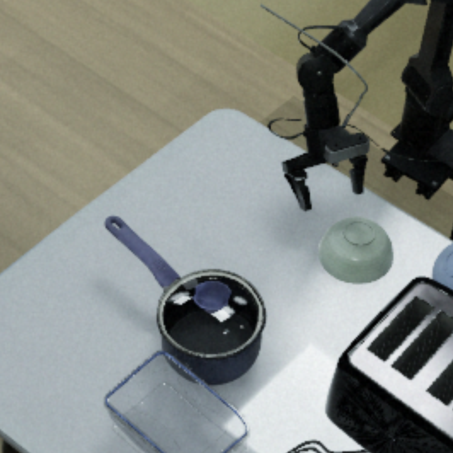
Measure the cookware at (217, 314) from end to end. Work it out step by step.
Real size ≈ 16.6 cm
Edge pixels: (156, 314), (265, 314)
Apparent size = 265 − 156 = 109 px
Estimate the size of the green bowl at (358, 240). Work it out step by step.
Real size ≈ 12.7 cm
Edge pixels: (318, 250), (393, 250)
Apparent size = 393 − 318 = 75 px
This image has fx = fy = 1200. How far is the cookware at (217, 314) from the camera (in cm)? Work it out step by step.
Distance = focal length × real size ÷ apparent size = 1200 × 16.6 ÷ 109 = 182.8 cm
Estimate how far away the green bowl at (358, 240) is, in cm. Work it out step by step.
Distance = focal length × real size ÷ apparent size = 1200 × 12.7 ÷ 75 = 203.2 cm
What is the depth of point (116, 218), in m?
1.92
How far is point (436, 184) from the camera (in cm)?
222.9
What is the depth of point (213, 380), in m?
1.85
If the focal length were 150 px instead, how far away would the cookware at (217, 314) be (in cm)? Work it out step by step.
Distance = focal length × real size ÷ apparent size = 150 × 16.6 ÷ 109 = 22.8 cm
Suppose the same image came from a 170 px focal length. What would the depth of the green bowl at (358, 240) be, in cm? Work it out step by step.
Distance = focal length × real size ÷ apparent size = 170 × 12.7 ÷ 75 = 28.8 cm
